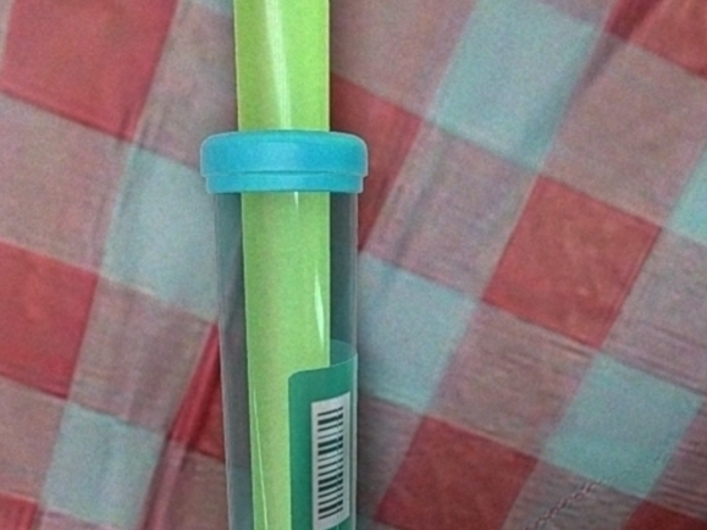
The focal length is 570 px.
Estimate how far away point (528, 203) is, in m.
0.129
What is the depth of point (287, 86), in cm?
10.0
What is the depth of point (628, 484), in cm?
14.6
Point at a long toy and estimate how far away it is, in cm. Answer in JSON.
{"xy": [296, 194], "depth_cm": 9.9}
